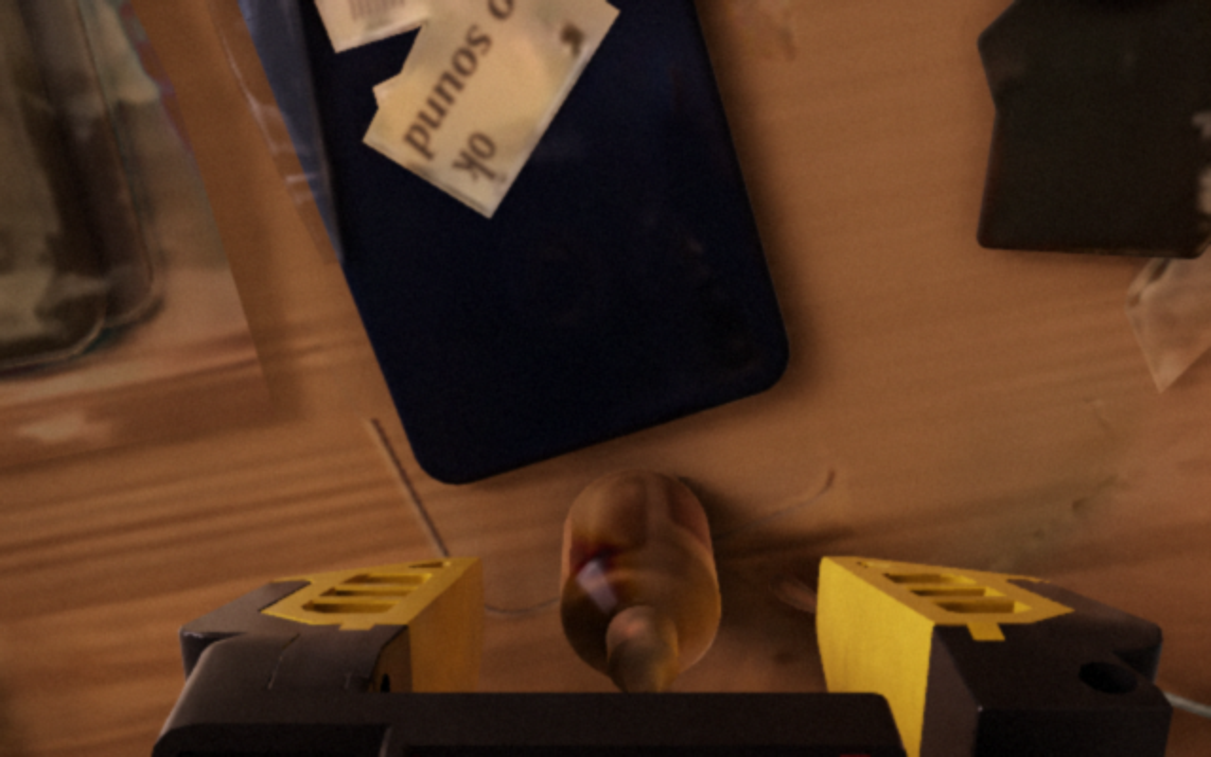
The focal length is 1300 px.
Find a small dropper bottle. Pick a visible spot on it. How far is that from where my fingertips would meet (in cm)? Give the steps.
Where the fingertips would meet: pixel (650, 592), depth ≈ 21.0 cm
Small dropper bottle: pixel (670, 572), depth ≈ 20.6 cm
Forward = object depth - fingertip depth = 20.6 - 21.0 = -0.4 cm
Right of the fingertips ≈ 0.3 cm
Down from the fingertips ≈ -0.4 cm
Straight-line distance = sqrt(forward^2 + right^2 + down^2) = sqrt((-0.4)^2 + 0.3^2 + (-0.4)^2) = 0.6 cm
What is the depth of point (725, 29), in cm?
21.0
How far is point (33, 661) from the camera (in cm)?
24.8
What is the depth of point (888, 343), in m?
0.228
